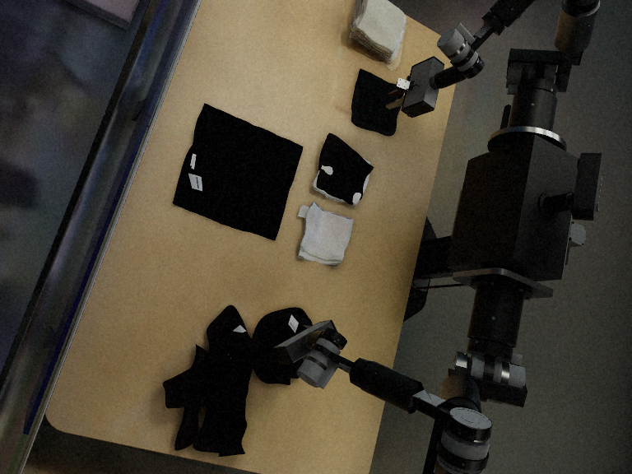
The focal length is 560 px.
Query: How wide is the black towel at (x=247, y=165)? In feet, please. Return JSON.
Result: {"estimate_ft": 1.0}
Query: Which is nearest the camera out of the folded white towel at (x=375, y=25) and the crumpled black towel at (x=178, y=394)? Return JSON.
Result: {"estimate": "crumpled black towel"}
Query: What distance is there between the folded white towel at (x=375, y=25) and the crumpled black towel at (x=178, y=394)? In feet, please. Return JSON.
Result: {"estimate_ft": 4.0}
